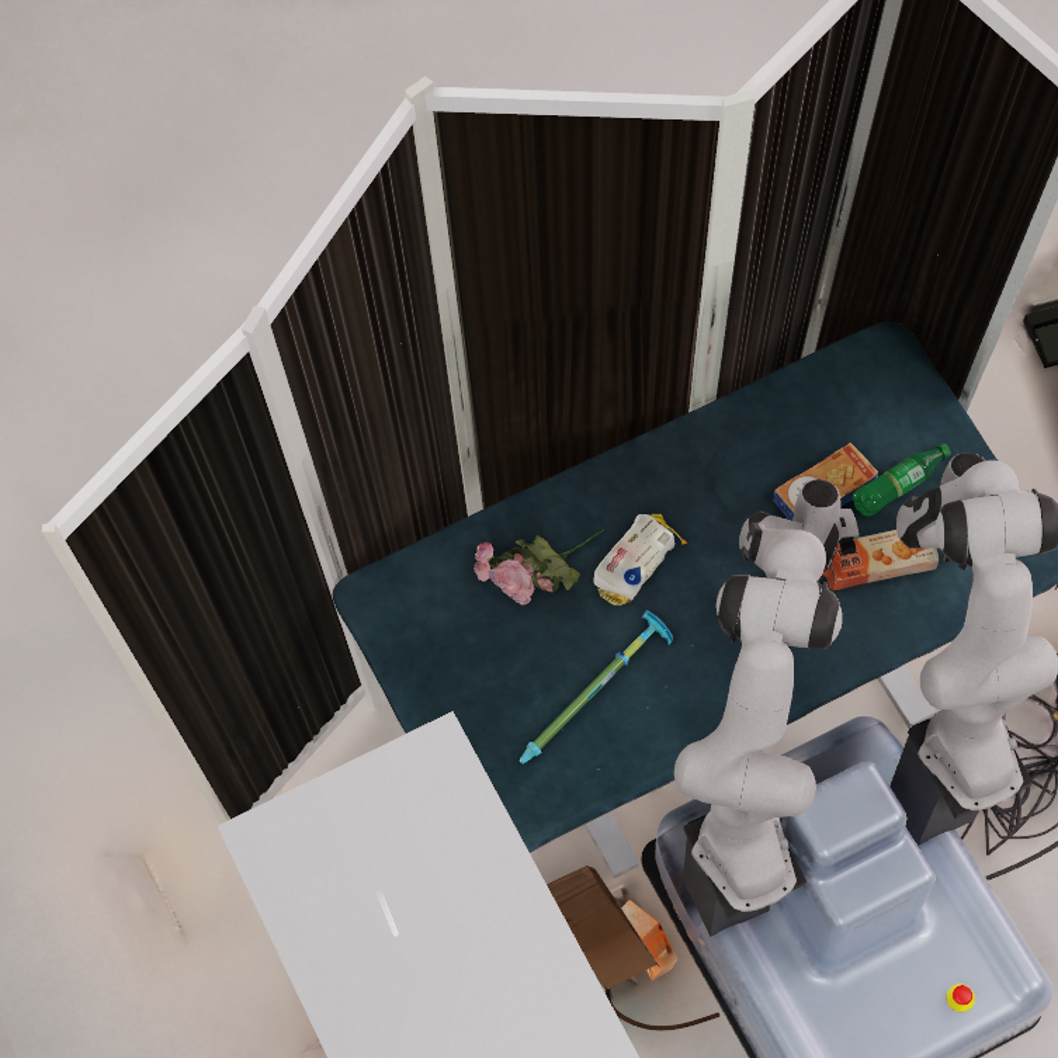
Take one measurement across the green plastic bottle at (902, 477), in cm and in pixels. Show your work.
True size ≈ 22.5 cm
Endpoints: (855, 508), (944, 451)
Size in pixels = √((944 - 855)² + (508 - 451)²) = 106 px
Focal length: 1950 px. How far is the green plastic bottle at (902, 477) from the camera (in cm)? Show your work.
Distance from the camera = focal length × true size / size in pixels = 1950 × 22.5 / 106 = 413.9 cm
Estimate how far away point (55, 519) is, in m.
3.131
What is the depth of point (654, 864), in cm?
448.4
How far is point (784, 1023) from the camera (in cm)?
412.2
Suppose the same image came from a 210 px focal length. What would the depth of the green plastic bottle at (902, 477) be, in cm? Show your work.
Distance from the camera = focal length × true size / size in pixels = 210 × 22.5 / 106 = 44.6 cm
